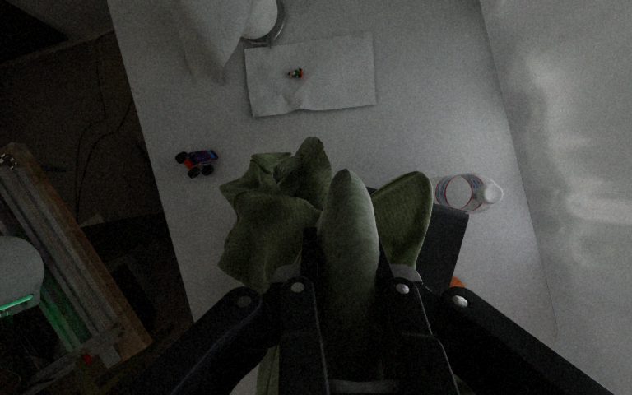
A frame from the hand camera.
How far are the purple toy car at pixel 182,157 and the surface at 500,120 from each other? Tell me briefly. Roughly 66.6 cm in a straight line.
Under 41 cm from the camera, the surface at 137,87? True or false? false
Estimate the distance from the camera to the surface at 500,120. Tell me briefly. Its depth is about 51.1 cm.
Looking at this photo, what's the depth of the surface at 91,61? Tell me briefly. Its depth is about 134.2 cm.
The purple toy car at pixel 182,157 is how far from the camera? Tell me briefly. The depth is 49.5 cm.
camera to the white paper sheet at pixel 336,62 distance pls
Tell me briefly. I'd say 52.7 cm.
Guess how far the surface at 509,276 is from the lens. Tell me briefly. It's about 52.2 cm away.
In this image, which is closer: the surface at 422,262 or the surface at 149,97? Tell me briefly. I'd say the surface at 422,262.
